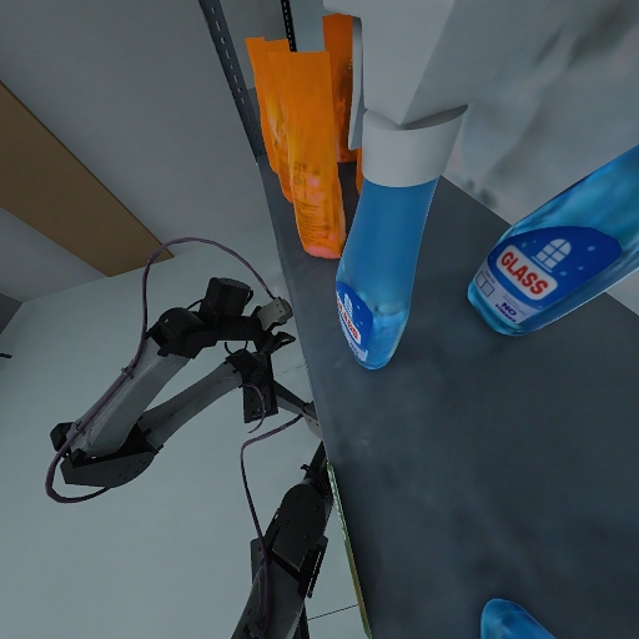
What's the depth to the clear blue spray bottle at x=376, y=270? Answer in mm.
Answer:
105 mm
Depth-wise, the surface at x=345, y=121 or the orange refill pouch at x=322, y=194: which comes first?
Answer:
the orange refill pouch at x=322, y=194
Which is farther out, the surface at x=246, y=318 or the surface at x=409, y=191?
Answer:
the surface at x=246, y=318
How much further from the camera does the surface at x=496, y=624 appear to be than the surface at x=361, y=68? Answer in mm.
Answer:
50 mm
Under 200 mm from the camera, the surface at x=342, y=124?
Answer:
no
